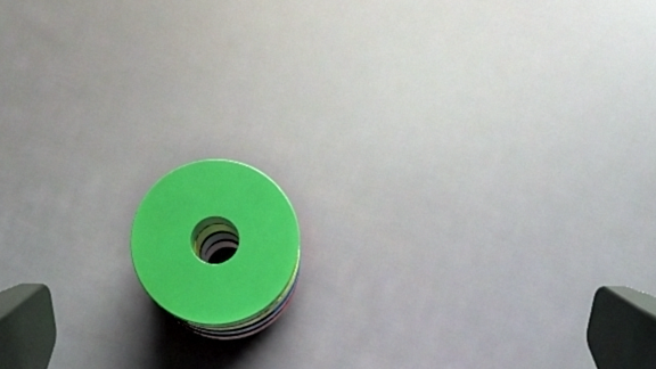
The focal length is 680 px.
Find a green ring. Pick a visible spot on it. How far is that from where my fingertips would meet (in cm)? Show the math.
Where the fingertips would meet: pixel (322, 315), depth ≈ 11.0 cm
Green ring: pixel (189, 203), depth ≈ 17.9 cm
Forward = object depth - fingertip depth = 17.9 - 11.0 = 6.9 cm
Right of the fingertips ≈ -3.2 cm
Down from the fingertips ≈ -2.4 cm
Distance = sqrt(forward^2 + right^2 + down^2) = sqrt(6.9^2 + (-3.2)^2 + (-2.4)^2) = 8.0 cm
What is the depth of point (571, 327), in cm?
20.7
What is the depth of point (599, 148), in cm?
21.7
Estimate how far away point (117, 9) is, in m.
0.225
